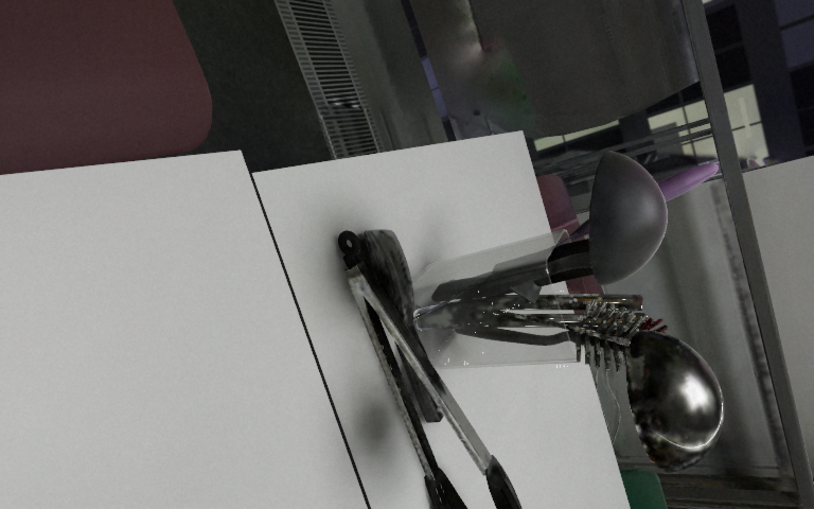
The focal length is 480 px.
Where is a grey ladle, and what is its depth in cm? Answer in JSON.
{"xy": [633, 199], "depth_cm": 29.6}
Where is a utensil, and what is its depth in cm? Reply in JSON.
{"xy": [595, 319], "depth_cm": 40.3}
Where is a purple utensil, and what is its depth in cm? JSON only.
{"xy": [671, 182], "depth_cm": 44.1}
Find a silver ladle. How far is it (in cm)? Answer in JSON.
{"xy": [671, 438], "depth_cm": 27.8}
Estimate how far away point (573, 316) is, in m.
0.49
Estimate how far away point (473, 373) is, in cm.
61.1
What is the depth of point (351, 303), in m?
0.44
